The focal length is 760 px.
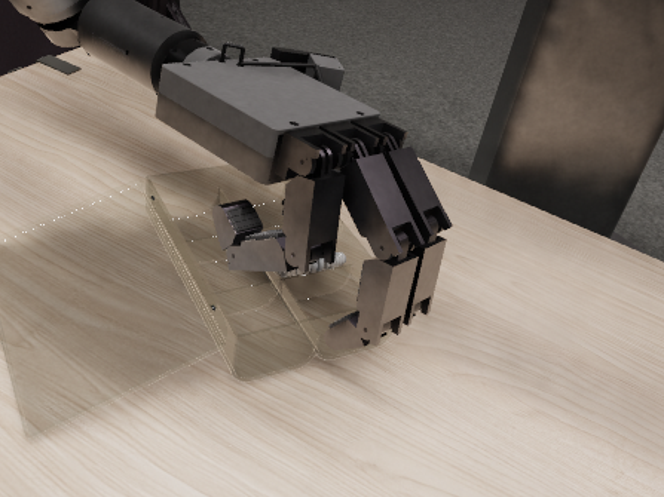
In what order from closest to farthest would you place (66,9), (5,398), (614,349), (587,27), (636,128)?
1. (5,398)
2. (66,9)
3. (614,349)
4. (587,27)
5. (636,128)

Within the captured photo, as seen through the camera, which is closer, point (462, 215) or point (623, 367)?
point (623, 367)

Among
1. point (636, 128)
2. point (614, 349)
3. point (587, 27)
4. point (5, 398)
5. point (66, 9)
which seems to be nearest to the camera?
point (5, 398)

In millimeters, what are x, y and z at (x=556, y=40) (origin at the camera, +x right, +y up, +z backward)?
(198, 184, -675)

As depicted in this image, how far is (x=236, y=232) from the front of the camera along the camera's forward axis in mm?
452

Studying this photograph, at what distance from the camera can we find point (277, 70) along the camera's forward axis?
0.494m

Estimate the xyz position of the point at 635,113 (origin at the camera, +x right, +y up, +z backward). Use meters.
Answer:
(0.277, 0.124, -0.705)

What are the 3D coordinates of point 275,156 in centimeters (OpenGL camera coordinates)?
(-3.1, 5.0, -40.9)

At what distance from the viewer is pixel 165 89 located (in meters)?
0.450

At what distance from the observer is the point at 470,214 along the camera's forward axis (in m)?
0.689

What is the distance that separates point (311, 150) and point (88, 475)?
214mm

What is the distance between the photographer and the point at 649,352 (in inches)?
22.90

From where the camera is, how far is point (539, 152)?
74.0cm

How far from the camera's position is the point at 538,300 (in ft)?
1.993

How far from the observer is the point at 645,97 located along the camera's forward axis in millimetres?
694

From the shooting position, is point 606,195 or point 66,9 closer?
point 66,9

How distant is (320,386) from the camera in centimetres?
49.6

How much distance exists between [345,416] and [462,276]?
18.5 cm

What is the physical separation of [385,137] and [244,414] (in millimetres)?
188

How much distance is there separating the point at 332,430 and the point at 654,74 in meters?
0.443

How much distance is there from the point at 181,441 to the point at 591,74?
19.08 inches

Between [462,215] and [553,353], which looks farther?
[462,215]

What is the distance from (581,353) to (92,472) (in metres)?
0.350
